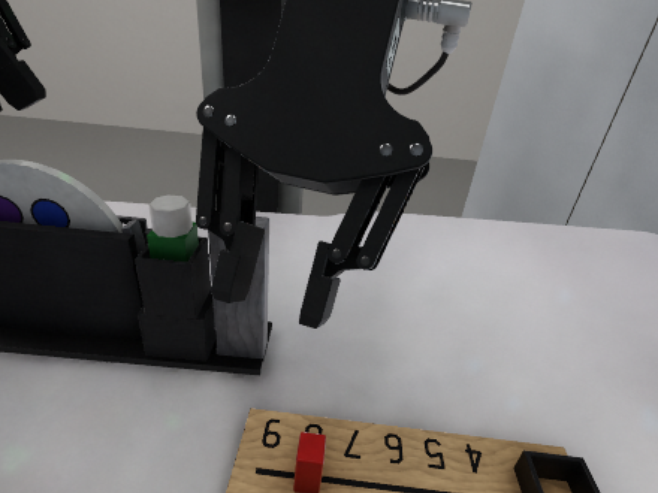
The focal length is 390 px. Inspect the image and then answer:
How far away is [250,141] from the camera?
146 millimetres

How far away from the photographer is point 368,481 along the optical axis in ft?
0.621

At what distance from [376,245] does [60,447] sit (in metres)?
0.193

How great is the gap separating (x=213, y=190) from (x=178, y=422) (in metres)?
0.141

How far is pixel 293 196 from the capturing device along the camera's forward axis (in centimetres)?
73.8

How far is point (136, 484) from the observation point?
0.621 ft

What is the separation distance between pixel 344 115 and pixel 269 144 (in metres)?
0.029

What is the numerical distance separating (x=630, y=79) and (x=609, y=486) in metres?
0.588

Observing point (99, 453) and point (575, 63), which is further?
point (575, 63)

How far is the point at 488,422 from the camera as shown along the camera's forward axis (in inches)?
9.27

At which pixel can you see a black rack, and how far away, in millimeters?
(148,324), 233 millimeters

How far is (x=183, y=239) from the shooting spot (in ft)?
0.685

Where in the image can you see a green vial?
(165, 224)

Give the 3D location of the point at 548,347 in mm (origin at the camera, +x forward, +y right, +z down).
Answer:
(295, 165, 75)

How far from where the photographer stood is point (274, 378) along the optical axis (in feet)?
0.815

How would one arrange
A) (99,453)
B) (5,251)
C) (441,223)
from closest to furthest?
(99,453) < (5,251) < (441,223)

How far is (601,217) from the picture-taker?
0.604 m

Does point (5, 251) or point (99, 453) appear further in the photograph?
point (5, 251)

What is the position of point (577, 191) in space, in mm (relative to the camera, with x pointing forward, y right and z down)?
(658, 422, -94)
